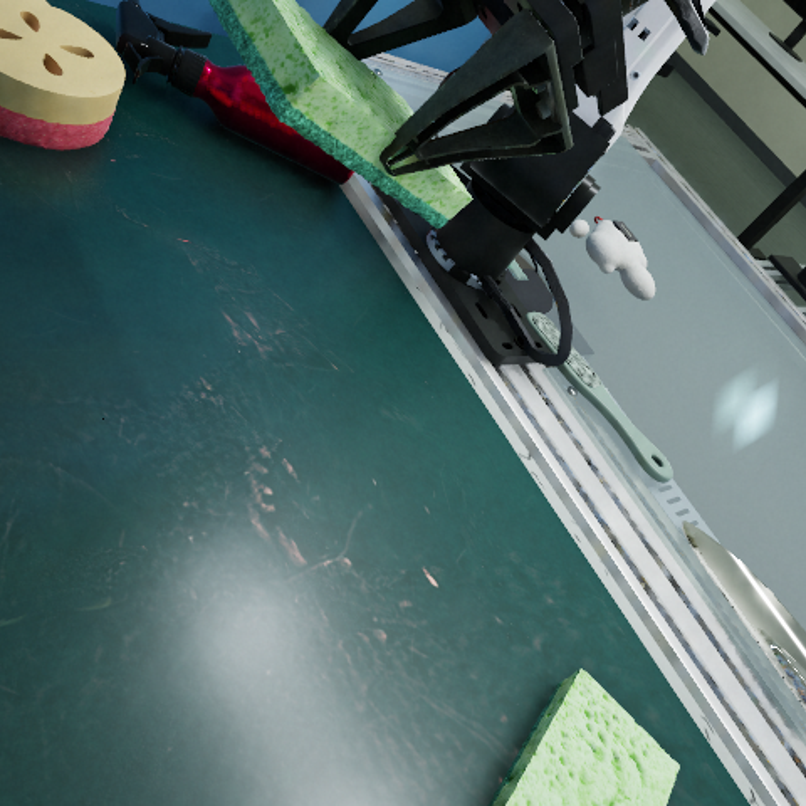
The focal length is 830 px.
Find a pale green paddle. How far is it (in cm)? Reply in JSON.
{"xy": [659, 464], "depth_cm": 62.7}
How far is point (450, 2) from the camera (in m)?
0.362
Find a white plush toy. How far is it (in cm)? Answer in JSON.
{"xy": [625, 247], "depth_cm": 81.6}
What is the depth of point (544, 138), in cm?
34.5
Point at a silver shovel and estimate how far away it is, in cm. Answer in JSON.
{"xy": [783, 640], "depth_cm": 57.1}
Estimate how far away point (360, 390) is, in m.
0.501
